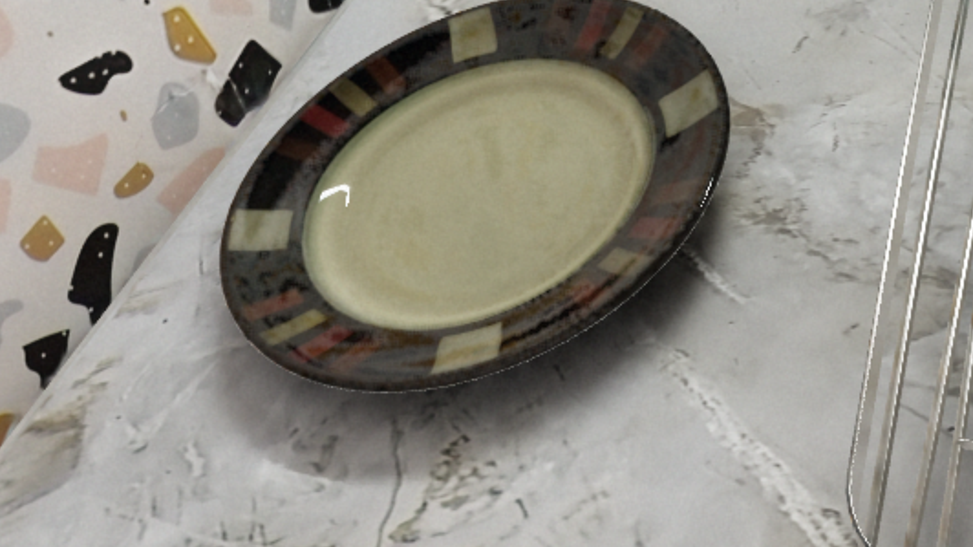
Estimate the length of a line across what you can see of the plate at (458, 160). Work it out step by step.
Actual size ≈ 22.2 cm
Edge pixels: (237, 325), (715, 60)
Size in the image = sqrt((715 - 237)^2 + (325 - 60)^2) = 547 px
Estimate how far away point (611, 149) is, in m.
0.439
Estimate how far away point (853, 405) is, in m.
0.332
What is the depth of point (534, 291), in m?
0.389
